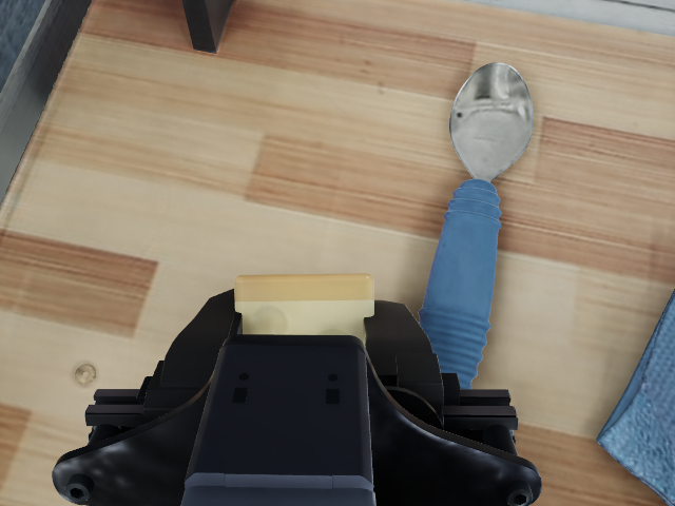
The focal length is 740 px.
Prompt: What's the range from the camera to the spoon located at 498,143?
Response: 10.9 inches

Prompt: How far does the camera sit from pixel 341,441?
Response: 4.5 inches

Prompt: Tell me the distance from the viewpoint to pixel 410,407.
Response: 6.2 inches

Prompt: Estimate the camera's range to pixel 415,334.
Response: 7.2 inches

